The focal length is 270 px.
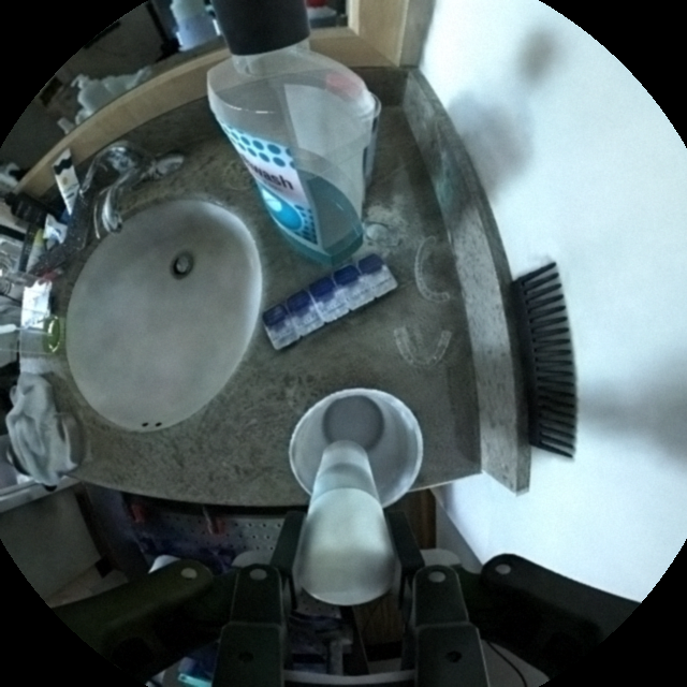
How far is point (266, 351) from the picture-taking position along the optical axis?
289 mm

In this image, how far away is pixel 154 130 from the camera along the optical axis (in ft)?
0.846

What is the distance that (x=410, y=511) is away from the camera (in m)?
1.116

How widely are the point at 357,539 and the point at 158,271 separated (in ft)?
1.902

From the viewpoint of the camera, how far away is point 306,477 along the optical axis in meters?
0.179

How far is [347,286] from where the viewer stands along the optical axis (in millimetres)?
277

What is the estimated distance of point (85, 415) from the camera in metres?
0.284

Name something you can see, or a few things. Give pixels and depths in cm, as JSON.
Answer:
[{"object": "mouthwash bottle", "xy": [256, 100], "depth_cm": 9.4}, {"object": "clear dental aligner", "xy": [426, 294], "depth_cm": 28.3}, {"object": "clear soap pump bottle", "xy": [46, 326], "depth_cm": 25.9}, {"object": "tap", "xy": [116, 156], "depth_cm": 22.2}]

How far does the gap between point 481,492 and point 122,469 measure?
0.515m

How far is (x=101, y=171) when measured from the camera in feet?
0.921

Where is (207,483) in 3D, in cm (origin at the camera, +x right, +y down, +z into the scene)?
(-16.8, 17.3, 27.7)

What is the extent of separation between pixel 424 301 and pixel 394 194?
142mm

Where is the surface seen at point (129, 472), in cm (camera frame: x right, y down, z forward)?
(-31.1, 18.8, 27.8)

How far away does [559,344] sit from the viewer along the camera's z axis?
0.159 m

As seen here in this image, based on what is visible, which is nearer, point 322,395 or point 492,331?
point 492,331

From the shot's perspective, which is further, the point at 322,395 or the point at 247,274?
the point at 247,274

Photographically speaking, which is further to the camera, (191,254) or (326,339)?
(191,254)

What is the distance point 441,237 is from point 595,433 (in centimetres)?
26.3
